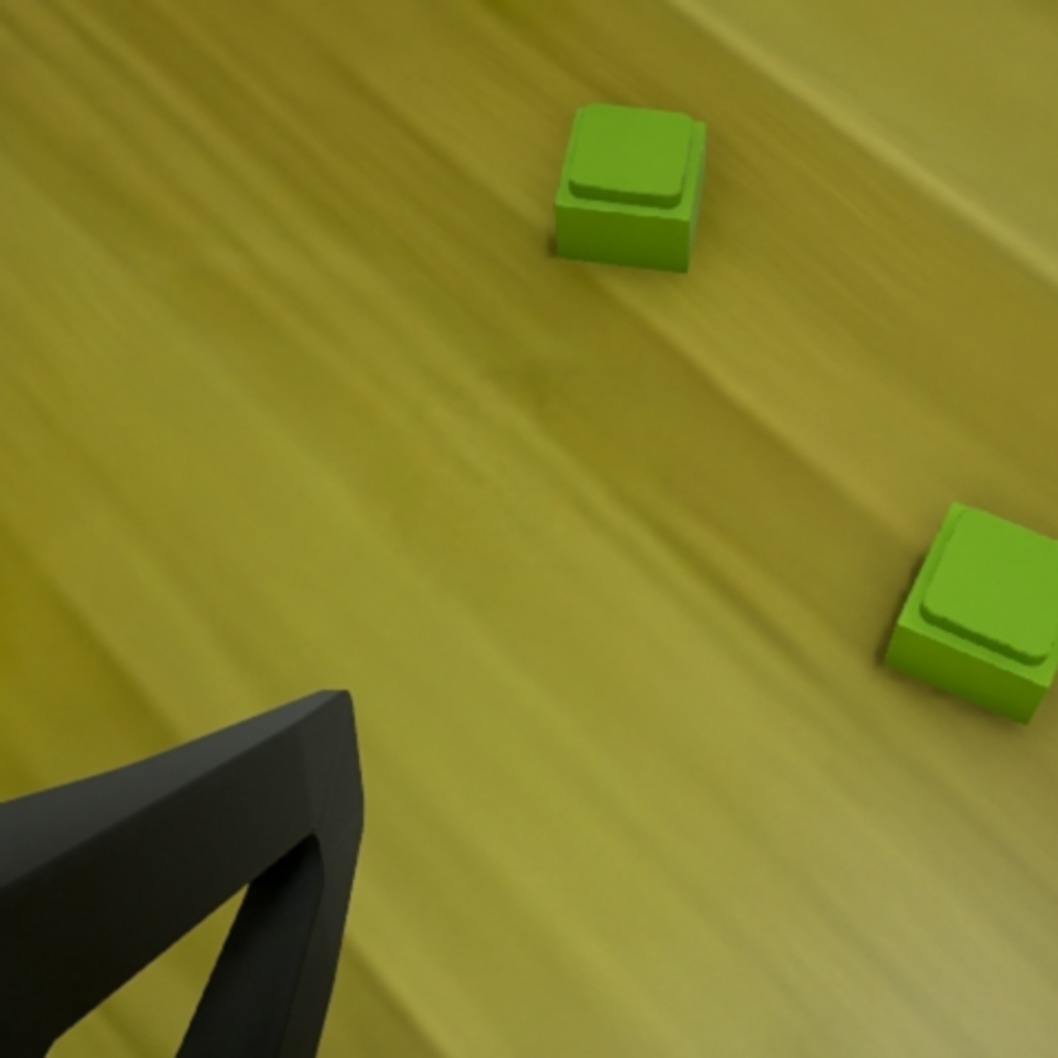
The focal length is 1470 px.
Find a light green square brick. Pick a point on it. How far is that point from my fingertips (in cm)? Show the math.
Where the fingertips would meet: pixel (756, 743), depth ≈ 13.5 cm
Light green square brick: pixel (1012, 624), depth ≈ 28.4 cm
Forward = object depth − fingertip depth = 28.4 − 13.5 = 14.9 cm
Right of the fingertips ≈ 5.5 cm
Down from the fingertips ≈ -0.1 cm
Total distance = √(forward² + right² + down²) = √(14.9² + 5.5² + (-0.1)²) = 15.9 cm
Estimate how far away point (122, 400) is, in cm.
33.2
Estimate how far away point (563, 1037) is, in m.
0.267
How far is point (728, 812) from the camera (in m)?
0.289
